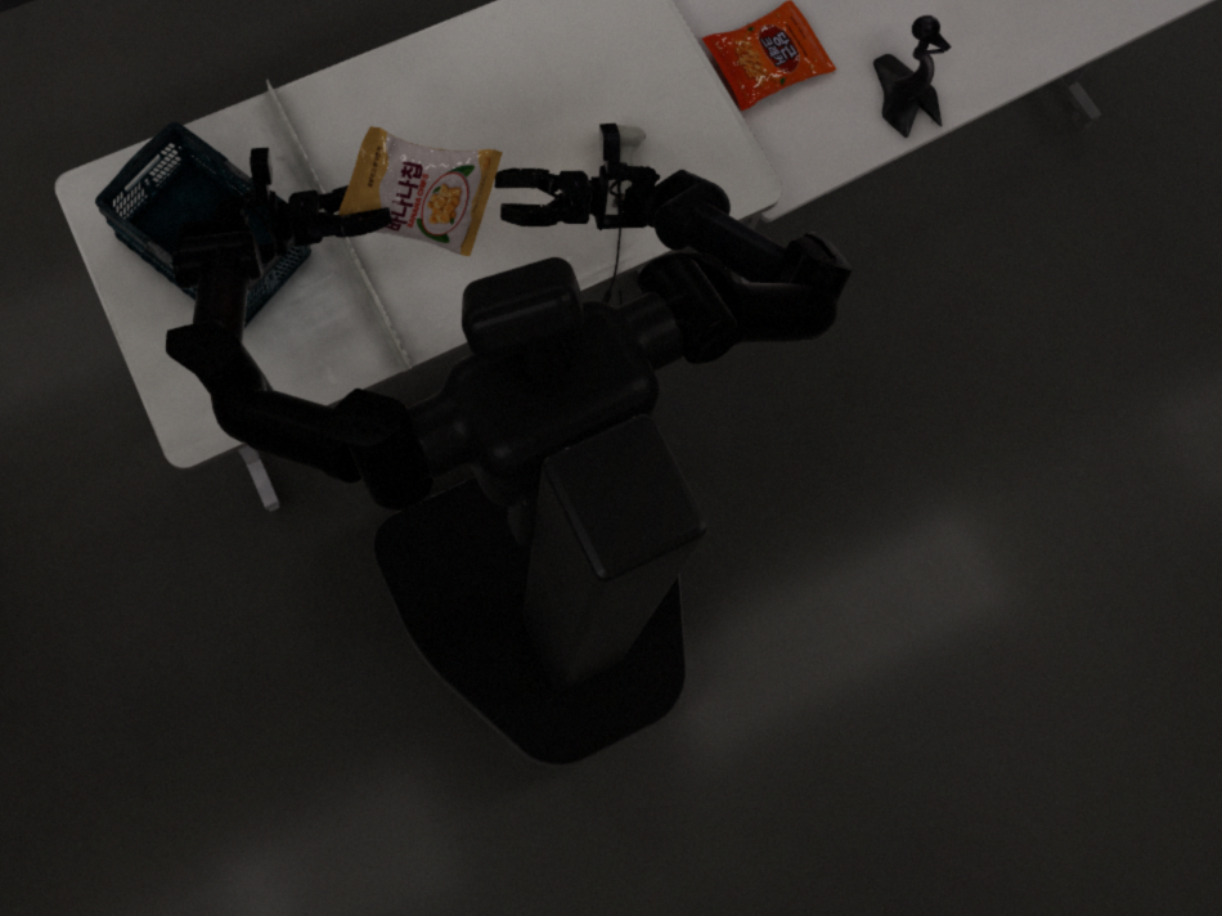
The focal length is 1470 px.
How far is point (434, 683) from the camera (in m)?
3.086
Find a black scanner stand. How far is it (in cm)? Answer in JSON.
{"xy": [903, 95], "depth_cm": 280.5}
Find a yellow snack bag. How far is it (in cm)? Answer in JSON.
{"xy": [445, 178], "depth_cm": 231.2}
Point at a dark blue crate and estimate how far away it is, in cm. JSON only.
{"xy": [193, 193], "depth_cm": 264.9}
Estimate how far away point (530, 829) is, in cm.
299.3
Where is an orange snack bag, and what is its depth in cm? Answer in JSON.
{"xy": [762, 43], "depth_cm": 281.7}
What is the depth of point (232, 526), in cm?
318.2
